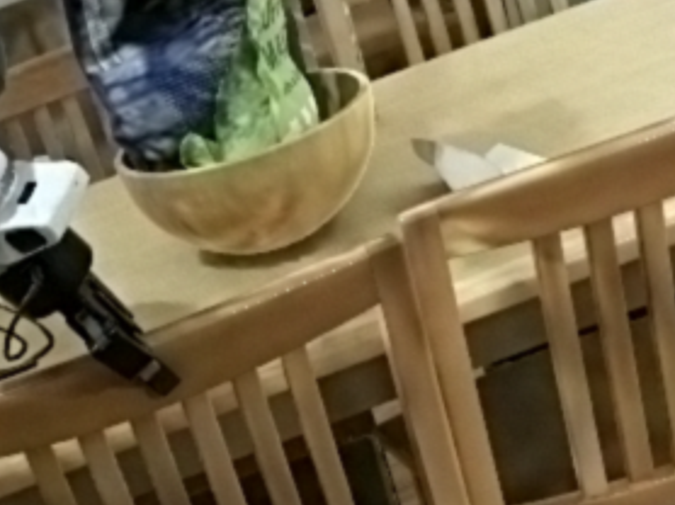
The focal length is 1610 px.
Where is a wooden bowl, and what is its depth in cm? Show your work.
Position in the image: (292, 173)
Opposite edges: (148, 220), (373, 126)
Size in the image = sqrt((373 - 148)^2 + (220 - 126)^2) = 244 px
Actual size: about 24.8 cm
Distance = focal length * actual size / size in the image = 1610 * 24.8 / 244 = 163.6 cm
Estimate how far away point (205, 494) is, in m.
1.970
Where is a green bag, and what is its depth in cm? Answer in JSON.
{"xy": [261, 98], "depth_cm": 164.2}
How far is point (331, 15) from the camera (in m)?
2.291
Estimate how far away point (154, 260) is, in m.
1.776
